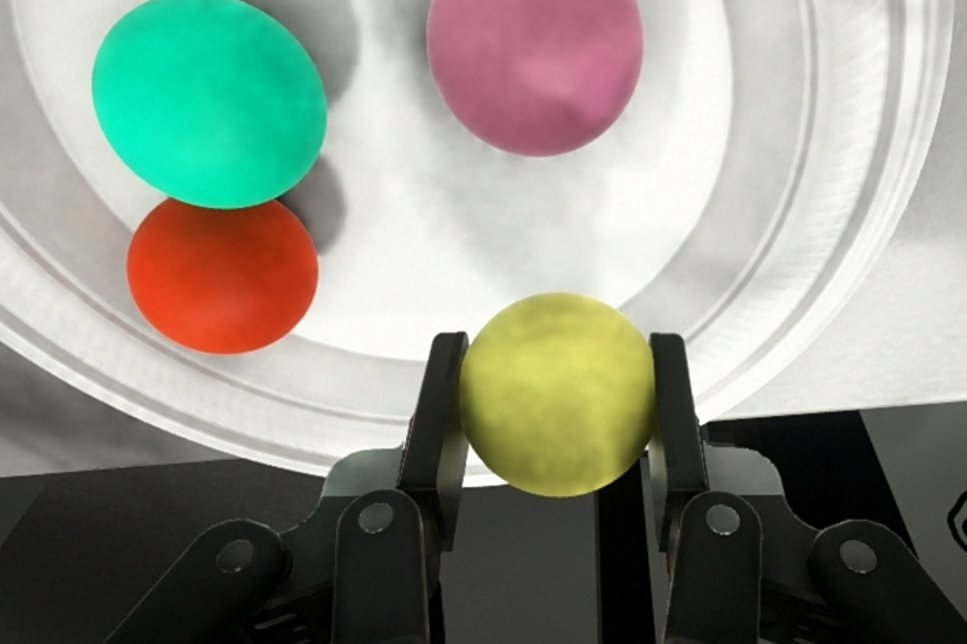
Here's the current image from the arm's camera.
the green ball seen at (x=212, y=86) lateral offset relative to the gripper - Left 5.8 cm
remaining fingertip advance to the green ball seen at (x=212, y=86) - 1.1 cm
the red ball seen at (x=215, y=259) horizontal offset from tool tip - Left 7.2 cm
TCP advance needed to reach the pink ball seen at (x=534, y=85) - 0.6 cm
